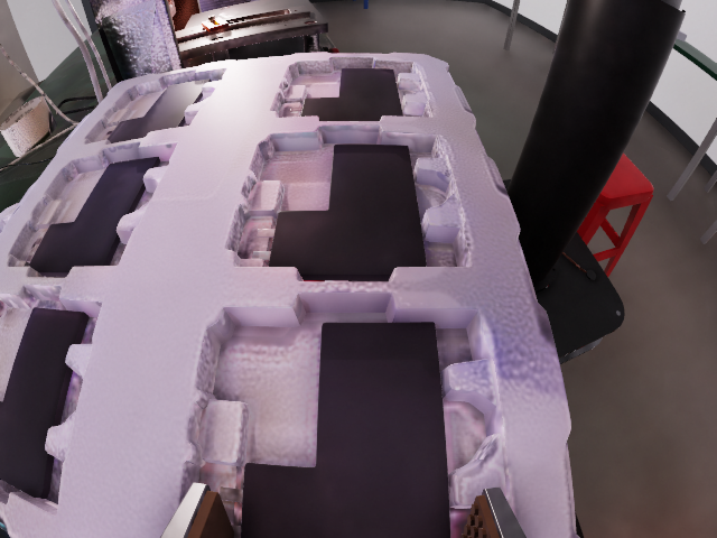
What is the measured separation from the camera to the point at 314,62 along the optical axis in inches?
8.97

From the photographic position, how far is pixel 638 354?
3.190ft

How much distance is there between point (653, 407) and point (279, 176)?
1.352m

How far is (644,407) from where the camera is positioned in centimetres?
86.2

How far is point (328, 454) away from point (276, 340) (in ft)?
0.141

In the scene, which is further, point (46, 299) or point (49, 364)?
point (46, 299)

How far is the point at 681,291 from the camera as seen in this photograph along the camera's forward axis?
1.116m

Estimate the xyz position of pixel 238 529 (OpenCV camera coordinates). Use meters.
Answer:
(-0.035, 0.075, 0.080)

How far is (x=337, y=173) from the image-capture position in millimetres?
160

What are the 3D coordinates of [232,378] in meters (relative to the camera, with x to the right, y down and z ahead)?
(-0.042, 0.036, 0.110)

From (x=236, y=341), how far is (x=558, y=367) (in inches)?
4.27

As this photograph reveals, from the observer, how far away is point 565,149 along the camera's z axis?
43.7cm

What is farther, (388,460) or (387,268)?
(387,268)

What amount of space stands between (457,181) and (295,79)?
0.509 ft

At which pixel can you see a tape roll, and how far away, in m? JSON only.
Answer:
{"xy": [24, 120], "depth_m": 0.323}

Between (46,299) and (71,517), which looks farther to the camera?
(46,299)

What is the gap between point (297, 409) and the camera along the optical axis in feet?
0.343

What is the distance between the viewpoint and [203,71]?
8.92 inches
